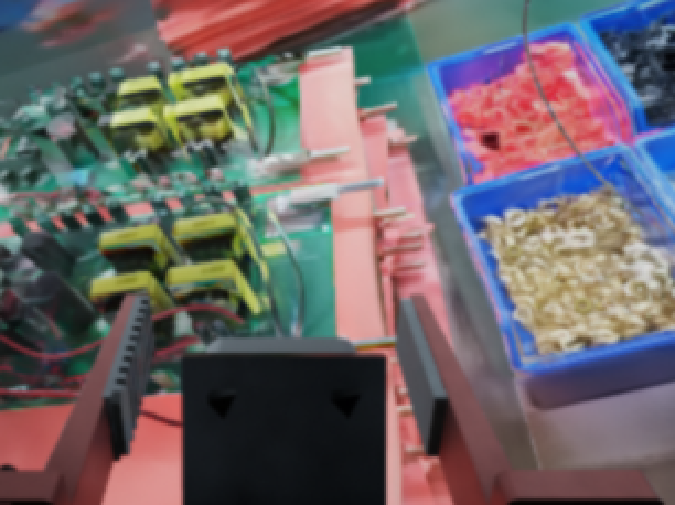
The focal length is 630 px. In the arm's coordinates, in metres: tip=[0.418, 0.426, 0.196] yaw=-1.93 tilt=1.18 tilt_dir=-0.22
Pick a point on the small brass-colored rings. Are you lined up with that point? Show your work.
Small brass-colored rings: at (594, 263)
Going straight down, the gripper lands at: (373, 477)
Offset right in the image: about 0.145 m
Offset up in the image: about 0.152 m
Image right, in the arm's axes = (cos(yaw), sin(yaw)) = (cos(-1.93), sin(-1.93)) = (-0.352, -0.936)
Image up, in the arm's axes = (-sin(yaw), cos(yaw)) = (0.936, -0.352)
Move = offset right * image right + offset up * image up = 0.145 * (-0.352, -0.936) + 0.152 * (0.936, -0.352) = (0.091, -0.189) m
Target = tip + move = (0.418, 0.426) + (0.091, -0.189) = (0.509, 0.237) m
Length of the move = sqrt(0.091^2 + (-0.189)^2) = 0.210 m
Lined up (within 0.02 m)? 0.210 >= 0.02, so no
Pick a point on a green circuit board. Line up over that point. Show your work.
Green circuit board: at (215, 124)
Going straight down, the gripper lands at: (373, 477)
Offset right in the image: about -0.078 m
Offset up in the image: about 0.231 m
Image right, in the arm's axes = (cos(yaw), sin(yaw)) = (cos(-1.93), sin(-1.93)) = (-0.352, -0.936)
Image up, in the arm's axes = (-sin(yaw), cos(yaw)) = (0.936, -0.352)
Move = offset right * image right + offset up * image up = -0.078 * (-0.352, -0.936) + 0.231 * (0.936, -0.352) = (0.244, -0.008) m
Target = tip + move = (0.418, 0.426) + (0.244, -0.008) = (0.662, 0.418) m
Length of the move = sqrt(0.244^2 + (-0.008)^2) = 0.244 m
Lined up to begin with (within 0.02 m)? 0.244 >= 0.02, so no
